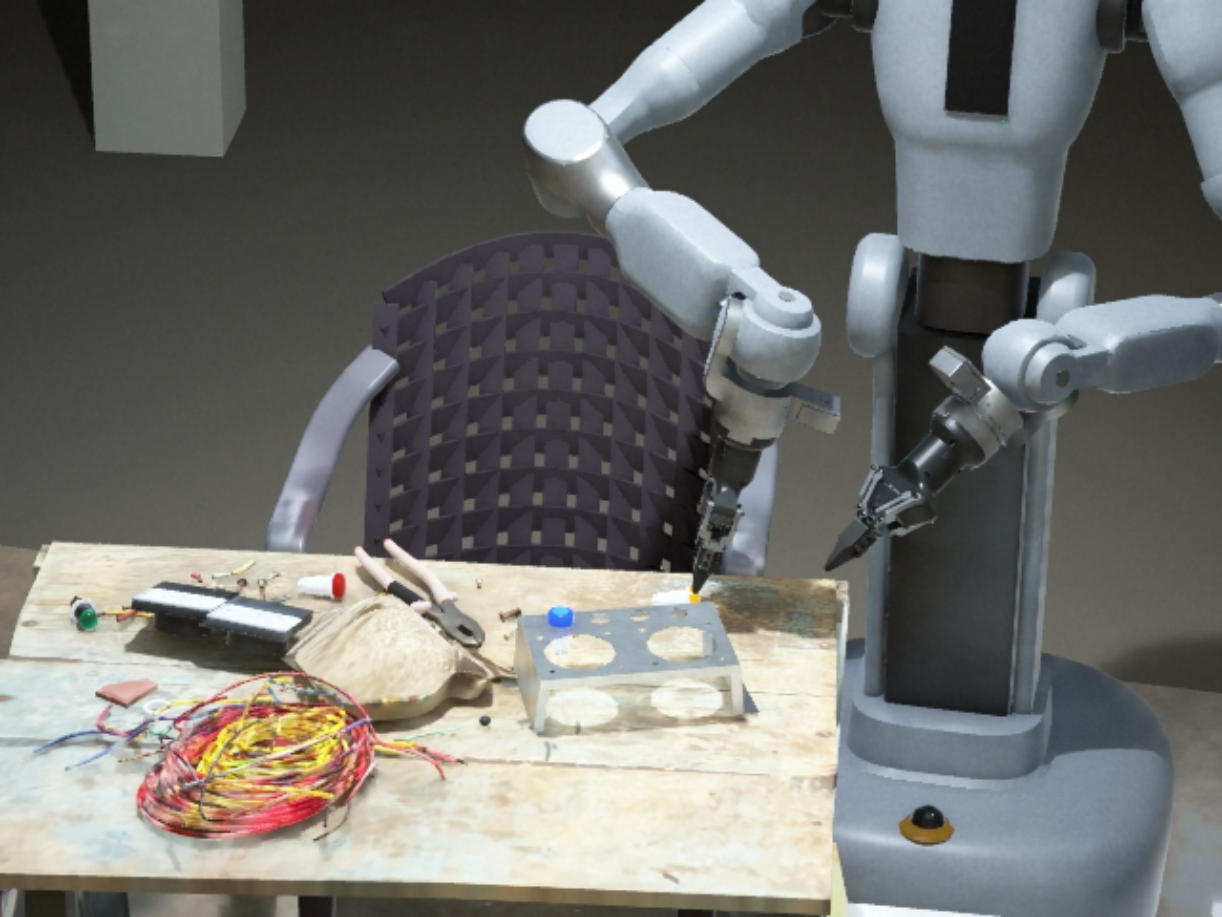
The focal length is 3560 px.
- Tell me if the voltmeter at pixel (264, 621) would slide into a 0.04 m opening without touching the sides.
= No
- how far is the pink handled pliers at pixel (447, 612) from the ammeter at pixel (184, 619) in real life
(Unit: m) Just the number.
= 0.28
